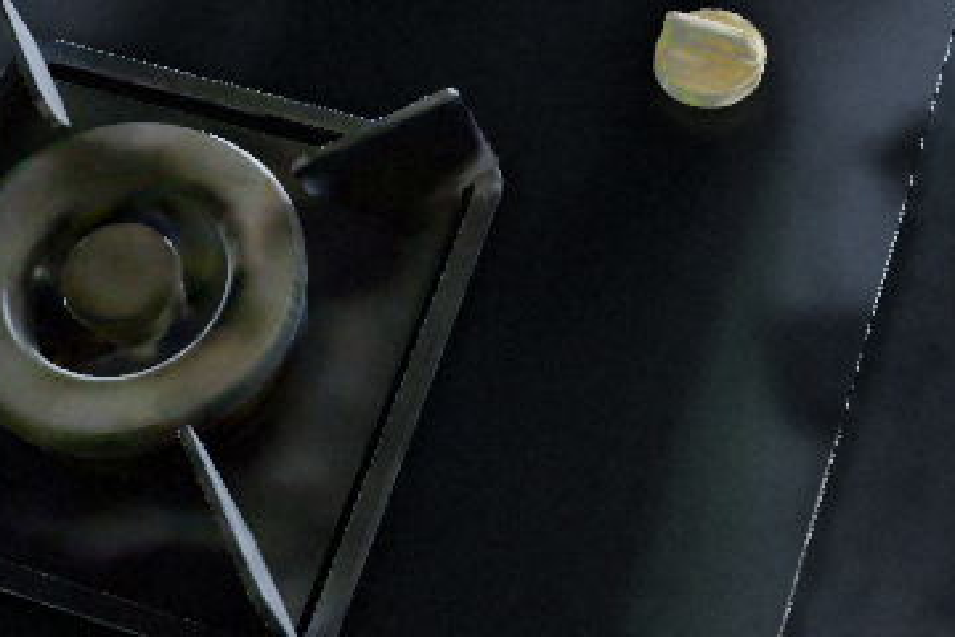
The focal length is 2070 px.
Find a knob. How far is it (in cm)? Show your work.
Location: (712, 65)
Edges: (655, 59), (763, 59)
Size in the image = 763 - 655 = 108 px
Physical size: about 4.1 cm
Depth = focal length * physical size / size in the image = 2070 * 4.1 / 108 = 78.6 cm
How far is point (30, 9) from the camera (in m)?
0.877
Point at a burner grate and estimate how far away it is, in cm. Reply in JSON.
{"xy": [441, 134], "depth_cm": 75.5}
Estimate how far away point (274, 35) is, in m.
0.851
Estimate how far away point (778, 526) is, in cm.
70.2
